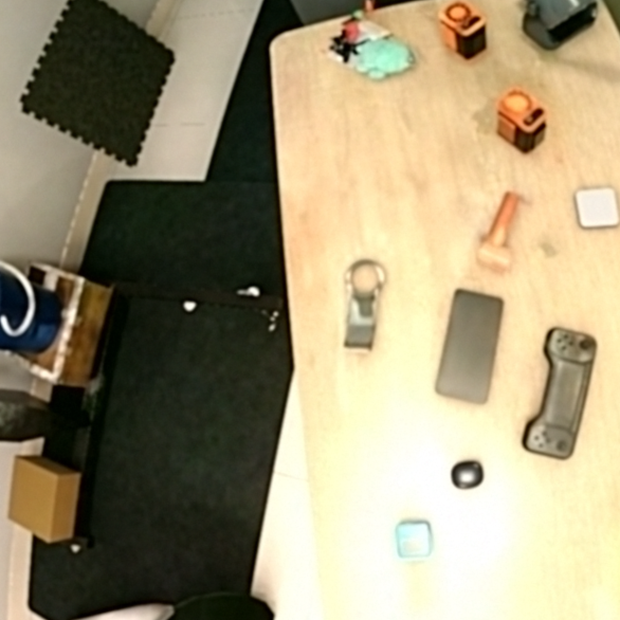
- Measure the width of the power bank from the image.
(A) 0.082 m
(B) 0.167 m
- A
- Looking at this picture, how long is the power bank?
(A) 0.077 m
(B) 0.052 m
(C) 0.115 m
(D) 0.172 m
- D
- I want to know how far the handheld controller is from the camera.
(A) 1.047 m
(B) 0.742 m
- B
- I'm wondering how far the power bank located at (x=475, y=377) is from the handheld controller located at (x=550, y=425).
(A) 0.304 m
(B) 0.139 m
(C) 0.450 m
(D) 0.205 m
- B
